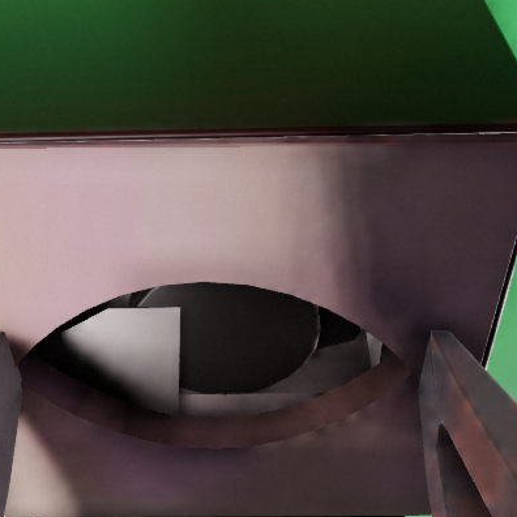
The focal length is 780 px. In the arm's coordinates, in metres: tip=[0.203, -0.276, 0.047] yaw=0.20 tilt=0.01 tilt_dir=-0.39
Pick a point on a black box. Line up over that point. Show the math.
Black box: pixel (299, 46)
Going straight down, the gripper lands at: (220, 325)
Gap right in the picture ~ 0.013 m
Gap up in the picture ~ 0.044 m
Picture right, in the arm's axes = (cos(yaw), sin(yaw)) = (cos(0.20), sin(0.20)) = (0.980, 0.199)
Picture up, in the arm's axes = (-sin(yaw), cos(yaw)) = (-0.199, 0.980)
Move = gap right * picture right + gap up * picture up = 0.013 * (0.980, 0.199) + 0.044 * (-0.199, 0.980) = (0.004, 0.046) m
Target = tip + move = (0.203, -0.276) + (0.004, 0.046) = (0.207, -0.230) m
Distance to move = sqrt(0.004**2 + 0.046**2) = 0.046 m
Already lined up (within 0.02 m)? 0.046 >= 0.02, so no
